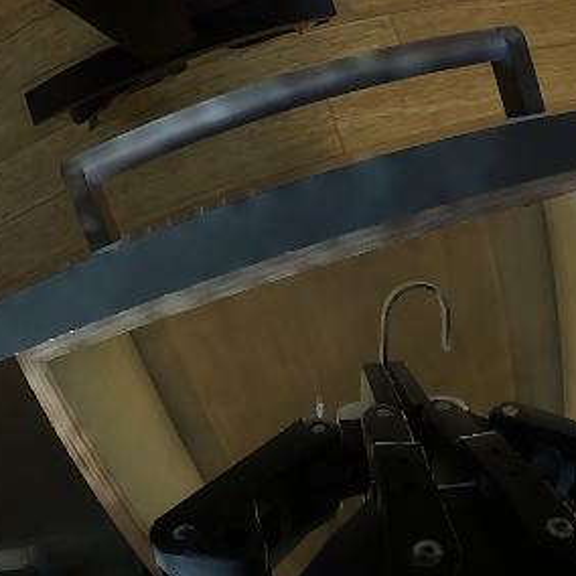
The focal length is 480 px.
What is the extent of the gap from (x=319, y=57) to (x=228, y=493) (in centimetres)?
97.3

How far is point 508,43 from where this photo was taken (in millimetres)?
141

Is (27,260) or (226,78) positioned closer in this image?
(226,78)

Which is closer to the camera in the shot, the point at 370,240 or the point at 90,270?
the point at 90,270

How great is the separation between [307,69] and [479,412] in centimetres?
22.6

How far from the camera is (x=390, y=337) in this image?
0.258 metres

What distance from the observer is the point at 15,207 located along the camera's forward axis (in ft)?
3.186

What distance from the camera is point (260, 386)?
264 mm

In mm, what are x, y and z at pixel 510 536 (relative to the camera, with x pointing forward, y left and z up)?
(74, -42, -46)

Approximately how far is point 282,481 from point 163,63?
830mm

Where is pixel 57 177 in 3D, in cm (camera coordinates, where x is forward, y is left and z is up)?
(95.9, 50.9, 25.3)

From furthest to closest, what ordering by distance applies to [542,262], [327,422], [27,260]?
[27,260], [542,262], [327,422]

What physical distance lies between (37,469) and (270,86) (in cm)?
39.0

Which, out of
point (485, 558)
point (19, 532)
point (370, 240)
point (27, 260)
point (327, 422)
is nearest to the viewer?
point (485, 558)

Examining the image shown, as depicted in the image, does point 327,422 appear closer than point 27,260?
Yes

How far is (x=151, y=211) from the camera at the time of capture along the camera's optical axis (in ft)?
3.241

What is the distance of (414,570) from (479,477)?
0.033 m

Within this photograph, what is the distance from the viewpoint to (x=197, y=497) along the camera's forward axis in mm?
91

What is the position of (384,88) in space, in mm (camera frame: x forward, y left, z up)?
(929, -196, 423)

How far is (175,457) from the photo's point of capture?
10.03 inches

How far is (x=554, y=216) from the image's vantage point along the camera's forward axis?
231mm

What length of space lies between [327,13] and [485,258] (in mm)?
710

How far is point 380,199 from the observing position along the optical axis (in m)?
0.126
